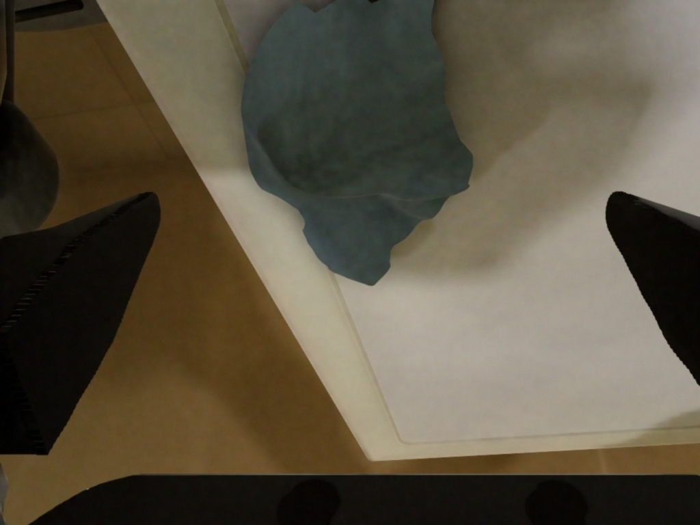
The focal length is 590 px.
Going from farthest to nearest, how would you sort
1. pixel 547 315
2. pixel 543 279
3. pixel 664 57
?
pixel 547 315 → pixel 543 279 → pixel 664 57

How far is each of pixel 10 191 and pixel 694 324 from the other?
1.215 ft

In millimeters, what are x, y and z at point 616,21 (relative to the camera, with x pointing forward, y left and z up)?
(158, -71, 64)

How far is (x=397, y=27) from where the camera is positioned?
139 mm

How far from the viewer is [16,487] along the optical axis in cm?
97.0

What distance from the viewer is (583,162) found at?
7.92 inches

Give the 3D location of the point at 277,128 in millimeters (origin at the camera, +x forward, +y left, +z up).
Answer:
(135, 16, 30)

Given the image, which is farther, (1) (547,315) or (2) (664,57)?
(1) (547,315)

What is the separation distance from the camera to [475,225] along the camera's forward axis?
230mm

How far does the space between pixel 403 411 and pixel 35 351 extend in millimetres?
333

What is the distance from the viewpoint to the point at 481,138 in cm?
19.3

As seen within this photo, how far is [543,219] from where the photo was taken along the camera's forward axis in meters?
0.226

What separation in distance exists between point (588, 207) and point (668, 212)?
4.67 inches

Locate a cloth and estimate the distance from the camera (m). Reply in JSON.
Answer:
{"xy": [366, 128], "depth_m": 0.136}

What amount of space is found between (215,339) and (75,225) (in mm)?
988

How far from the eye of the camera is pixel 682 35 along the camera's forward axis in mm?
162

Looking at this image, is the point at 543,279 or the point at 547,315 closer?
the point at 543,279

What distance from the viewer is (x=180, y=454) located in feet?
3.108
